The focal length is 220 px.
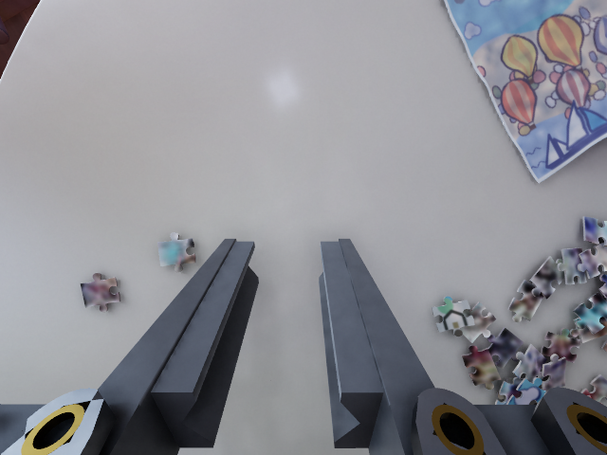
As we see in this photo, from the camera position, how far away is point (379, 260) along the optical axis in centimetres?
13.1

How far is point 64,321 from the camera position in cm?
13.0

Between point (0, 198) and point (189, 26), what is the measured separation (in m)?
0.148

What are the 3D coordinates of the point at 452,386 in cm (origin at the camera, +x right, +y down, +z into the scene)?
(9.0, 9.6, 13.4)

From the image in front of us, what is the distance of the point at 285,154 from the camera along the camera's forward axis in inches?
5.08

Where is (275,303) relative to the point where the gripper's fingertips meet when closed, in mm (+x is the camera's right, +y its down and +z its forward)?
(-10, 30, 39)

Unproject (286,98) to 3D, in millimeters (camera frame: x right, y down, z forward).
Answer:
(-10, -75, 128)

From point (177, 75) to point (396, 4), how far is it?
0.435 feet

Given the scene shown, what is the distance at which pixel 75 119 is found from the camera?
0.127m

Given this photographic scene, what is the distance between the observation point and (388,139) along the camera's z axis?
129 millimetres

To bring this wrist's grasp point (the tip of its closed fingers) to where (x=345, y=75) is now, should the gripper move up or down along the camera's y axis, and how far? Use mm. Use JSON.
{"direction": "up", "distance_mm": 104}

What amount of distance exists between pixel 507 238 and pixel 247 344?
0.167 m

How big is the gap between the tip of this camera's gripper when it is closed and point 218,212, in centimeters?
6.2

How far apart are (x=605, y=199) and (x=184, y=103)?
0.254 meters

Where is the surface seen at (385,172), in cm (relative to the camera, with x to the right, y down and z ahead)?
(4.8, -3.2, 13.0)

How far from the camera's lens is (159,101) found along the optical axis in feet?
0.419

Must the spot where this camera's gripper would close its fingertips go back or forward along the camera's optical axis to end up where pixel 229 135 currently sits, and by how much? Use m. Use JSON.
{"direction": "forward", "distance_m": 0.036}

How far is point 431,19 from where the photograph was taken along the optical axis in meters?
0.128

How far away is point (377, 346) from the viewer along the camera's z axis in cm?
4.7

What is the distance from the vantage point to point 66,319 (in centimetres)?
13.0

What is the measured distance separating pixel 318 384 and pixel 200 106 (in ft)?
0.583

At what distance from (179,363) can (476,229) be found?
0.513 ft
